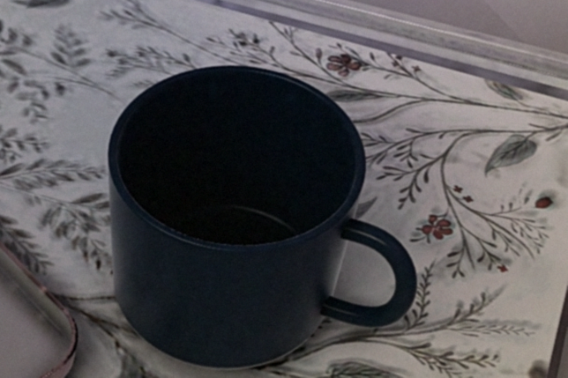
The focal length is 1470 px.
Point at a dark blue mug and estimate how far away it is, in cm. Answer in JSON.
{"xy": [213, 176], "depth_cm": 62.9}
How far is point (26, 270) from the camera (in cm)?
59.6
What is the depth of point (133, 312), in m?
0.579
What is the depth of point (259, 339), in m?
0.566
